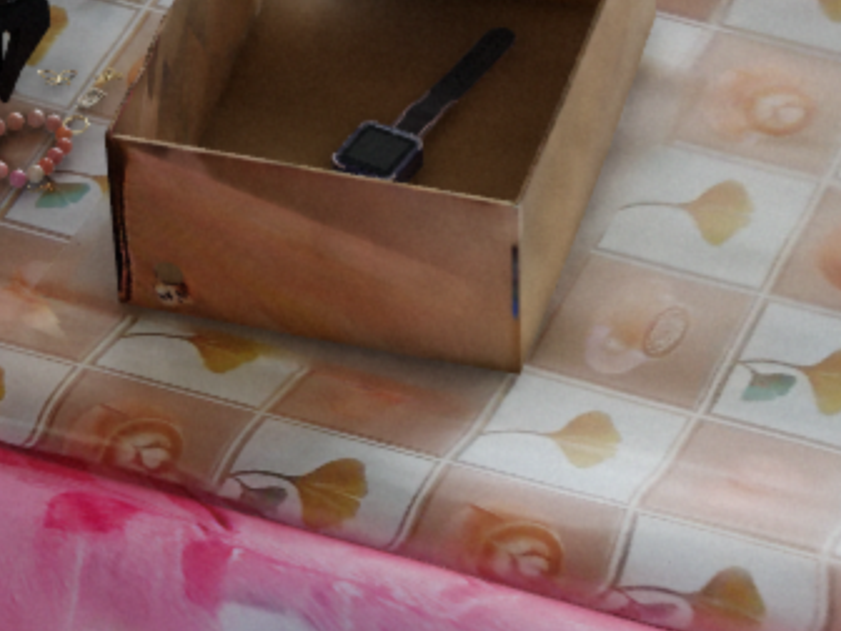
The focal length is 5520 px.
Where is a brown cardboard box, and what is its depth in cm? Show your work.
Location: (386, 6)
Endpoints: (153, 35), (617, 120)
Size in pixels = √((617 − 153)² + (120 − 35)²) = 472 px
Actual size ≈ 26.3 cm
Distance = focal length × actual size ÷ size in pixels = 5520 × 26.3 ÷ 472 = 307.6 cm
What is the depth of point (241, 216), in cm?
291.7
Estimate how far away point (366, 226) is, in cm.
289.5
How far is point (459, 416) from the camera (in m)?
2.90
